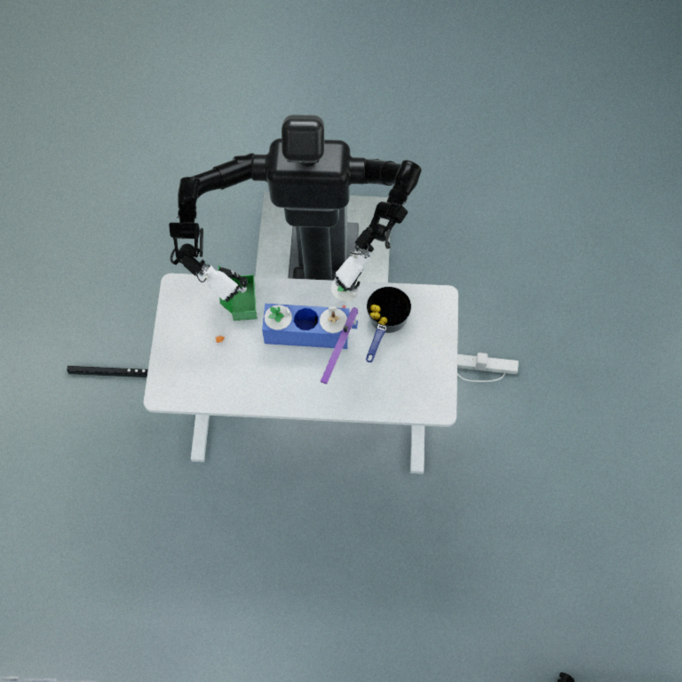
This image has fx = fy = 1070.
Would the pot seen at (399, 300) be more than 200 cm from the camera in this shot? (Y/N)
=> Y
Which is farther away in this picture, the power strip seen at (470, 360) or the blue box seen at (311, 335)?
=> The power strip
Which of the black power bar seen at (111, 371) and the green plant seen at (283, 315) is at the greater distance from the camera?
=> The black power bar
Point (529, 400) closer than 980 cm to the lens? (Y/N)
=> Y
